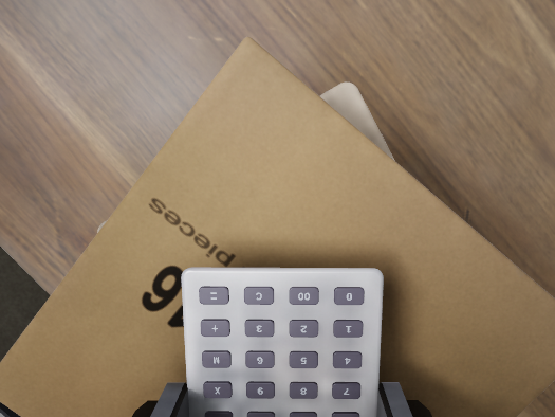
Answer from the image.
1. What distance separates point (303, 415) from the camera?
0.134 metres or so.
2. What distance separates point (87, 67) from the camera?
0.342 metres or so.
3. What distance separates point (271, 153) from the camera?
0.149 metres or so.
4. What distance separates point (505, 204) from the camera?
0.348 metres or so.
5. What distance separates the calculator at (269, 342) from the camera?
0.132 metres or so.
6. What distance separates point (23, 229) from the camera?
0.365 metres or so.
